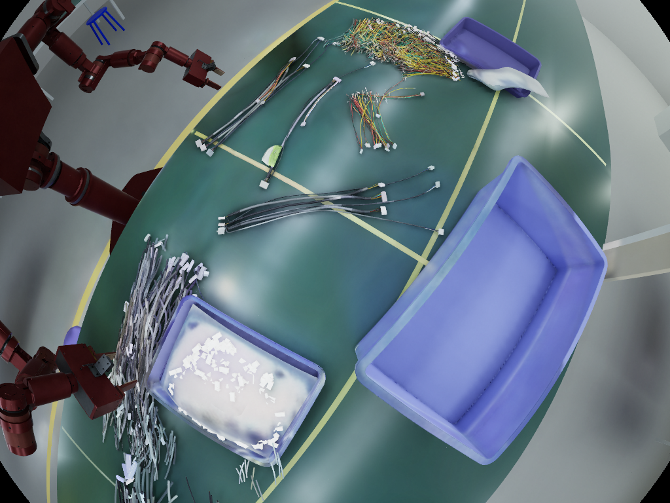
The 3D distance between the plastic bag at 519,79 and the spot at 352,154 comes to 59cm.
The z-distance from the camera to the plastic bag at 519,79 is 57cm.
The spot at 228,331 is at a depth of 50cm.
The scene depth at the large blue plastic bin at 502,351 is 51cm.
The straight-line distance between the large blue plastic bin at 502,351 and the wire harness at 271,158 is 69cm.
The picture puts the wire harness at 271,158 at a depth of 58cm.
